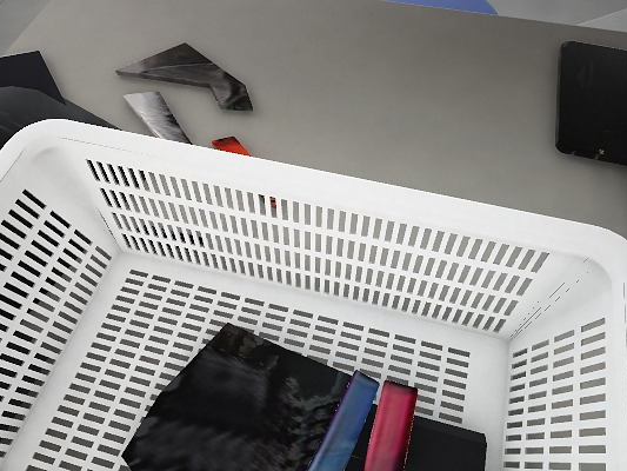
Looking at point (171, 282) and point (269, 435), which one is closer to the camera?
point (269, 435)

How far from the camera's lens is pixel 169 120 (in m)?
0.448

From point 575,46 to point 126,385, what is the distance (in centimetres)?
53.5

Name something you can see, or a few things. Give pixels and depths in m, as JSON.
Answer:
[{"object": "blue lighter", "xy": [344, 437], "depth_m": 0.276}, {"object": "red lighter", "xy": [392, 397], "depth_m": 0.288}, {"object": "grey flat strip", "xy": [152, 112], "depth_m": 0.455}, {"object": "white basket", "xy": [622, 292], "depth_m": 0.229}, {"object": "phone", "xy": [607, 107], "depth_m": 0.430}, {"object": "grey angular slab", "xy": [193, 62], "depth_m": 0.492}]

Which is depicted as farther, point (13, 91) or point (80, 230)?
point (13, 91)

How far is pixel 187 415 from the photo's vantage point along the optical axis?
296 mm

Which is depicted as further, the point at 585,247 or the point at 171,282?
the point at 171,282

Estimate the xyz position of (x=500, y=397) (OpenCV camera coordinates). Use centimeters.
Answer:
(13.0, 11.2, 31.2)

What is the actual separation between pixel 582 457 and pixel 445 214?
140mm

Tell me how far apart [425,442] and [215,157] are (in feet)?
0.722

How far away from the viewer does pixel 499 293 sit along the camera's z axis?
29.6 cm

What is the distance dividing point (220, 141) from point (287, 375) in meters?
0.231

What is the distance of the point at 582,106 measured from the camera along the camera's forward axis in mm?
433

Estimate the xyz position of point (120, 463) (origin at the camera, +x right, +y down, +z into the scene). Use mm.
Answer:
(-127, 150, 304)

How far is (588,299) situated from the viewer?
0.837ft

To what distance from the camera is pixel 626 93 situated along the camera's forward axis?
438 millimetres

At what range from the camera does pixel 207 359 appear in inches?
12.34

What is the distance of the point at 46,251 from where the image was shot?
365 mm
